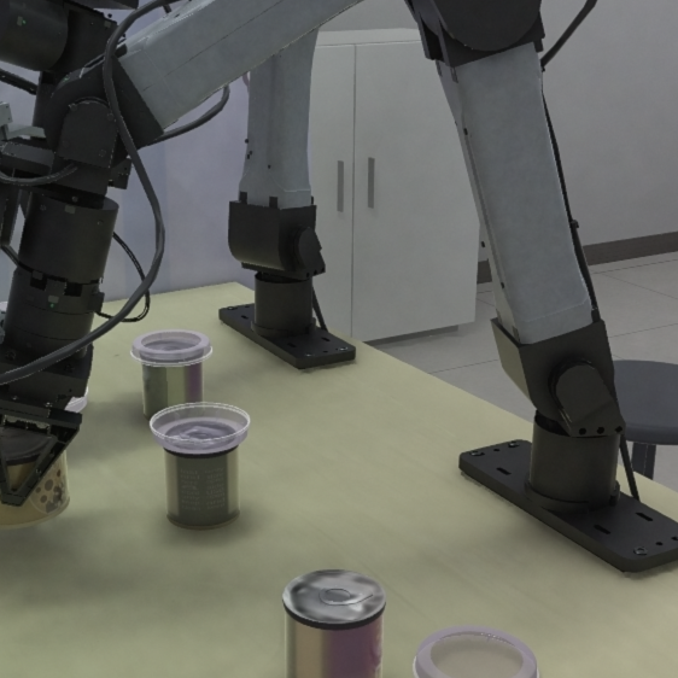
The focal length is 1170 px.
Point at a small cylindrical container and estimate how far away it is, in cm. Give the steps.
Pixel: (351, 659)
Edge pixels: (285, 644), (382, 644)
Size in pixels = 382 - 285 = 97 px
Real size ≈ 5.4 cm
Depth = focal length * real size / size in pixels = 1170 * 5.4 / 97 = 65.1 cm
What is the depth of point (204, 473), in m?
0.837
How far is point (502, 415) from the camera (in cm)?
105.7
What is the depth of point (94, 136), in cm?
69.7
